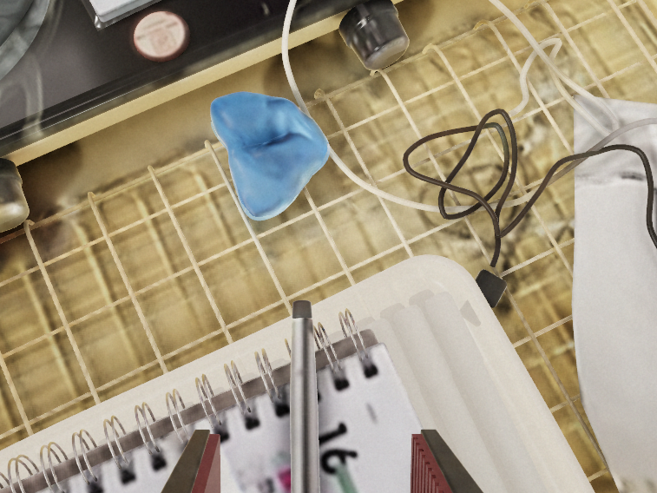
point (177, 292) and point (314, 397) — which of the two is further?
point (177, 292)

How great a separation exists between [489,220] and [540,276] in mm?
41

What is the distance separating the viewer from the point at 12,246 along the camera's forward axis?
34.9 centimetres

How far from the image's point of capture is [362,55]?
0.359 metres

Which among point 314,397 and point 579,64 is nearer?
point 314,397

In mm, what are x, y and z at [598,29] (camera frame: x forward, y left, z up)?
(407, -161, 130)

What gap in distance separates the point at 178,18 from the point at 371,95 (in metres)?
0.117

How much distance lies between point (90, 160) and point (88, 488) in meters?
0.192

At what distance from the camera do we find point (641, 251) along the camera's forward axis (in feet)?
1.134

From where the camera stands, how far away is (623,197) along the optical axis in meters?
0.353

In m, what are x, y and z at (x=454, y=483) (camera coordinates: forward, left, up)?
(0.161, -0.031, -0.058)

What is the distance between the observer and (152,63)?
0.329 metres

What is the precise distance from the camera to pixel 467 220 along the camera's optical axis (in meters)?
0.349

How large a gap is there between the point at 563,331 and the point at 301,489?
0.187m

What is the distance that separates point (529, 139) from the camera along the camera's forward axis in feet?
1.266

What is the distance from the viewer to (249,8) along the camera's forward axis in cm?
34.0

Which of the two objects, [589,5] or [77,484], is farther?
[589,5]

